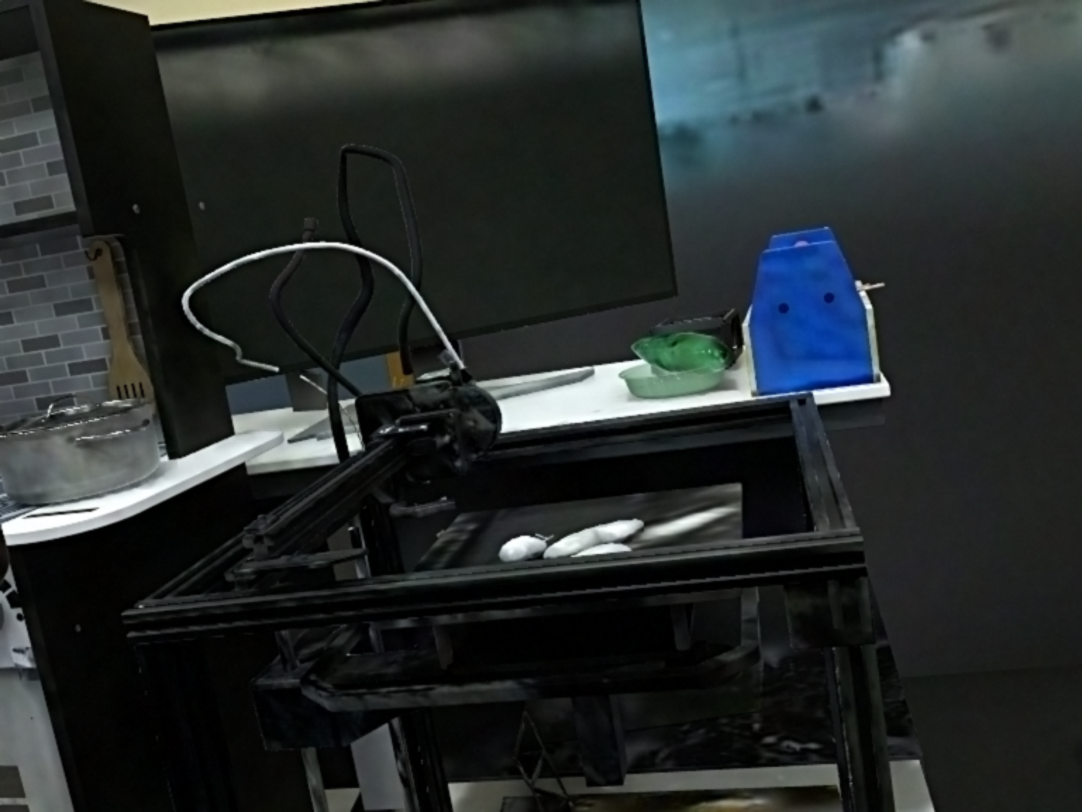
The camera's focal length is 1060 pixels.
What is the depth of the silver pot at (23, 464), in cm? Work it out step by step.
Real size ≈ 5.4 cm
Edge pixels: (73, 424), (90, 495)
Apparent size = √((90 − 73)² + (495 − 424)²) = 73 px
Depth = focal length × real size ÷ apparent size = 1060 × 5.4 ÷ 73 = 78.4 cm
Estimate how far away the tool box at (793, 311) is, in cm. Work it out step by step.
Real size ≈ 11.5 cm
Edge pixels: (745, 317), (870, 303)
Apparent size = √((870 − 745)² + (317 − 303)²) = 126 px
Depth = focal length × real size ÷ apparent size = 1060 × 11.5 ÷ 126 = 96.7 cm
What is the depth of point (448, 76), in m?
1.181
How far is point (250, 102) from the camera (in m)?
1.123
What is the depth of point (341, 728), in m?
0.733
